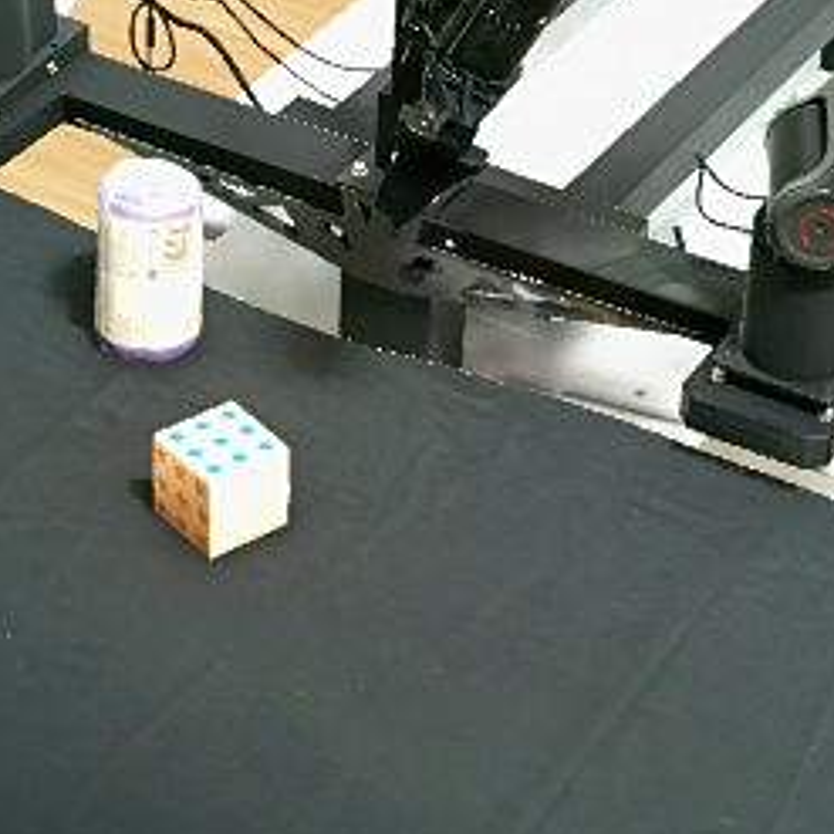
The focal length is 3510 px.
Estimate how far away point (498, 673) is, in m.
1.956
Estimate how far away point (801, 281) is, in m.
2.026
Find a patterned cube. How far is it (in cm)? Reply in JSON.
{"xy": [217, 494], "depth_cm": 200.5}
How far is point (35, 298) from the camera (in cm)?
223.6
